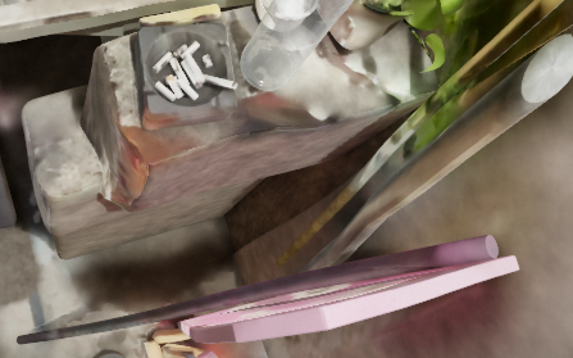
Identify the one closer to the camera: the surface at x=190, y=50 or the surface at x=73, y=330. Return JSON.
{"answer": "surface at x=190, y=50"}
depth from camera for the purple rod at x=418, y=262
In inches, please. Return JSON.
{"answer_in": 22.3}
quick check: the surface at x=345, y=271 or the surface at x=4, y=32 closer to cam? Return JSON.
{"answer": "surface at x=4, y=32"}
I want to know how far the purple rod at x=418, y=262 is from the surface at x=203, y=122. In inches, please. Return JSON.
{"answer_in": 9.6}
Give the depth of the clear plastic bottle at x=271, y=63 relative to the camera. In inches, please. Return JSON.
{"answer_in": 22.3}
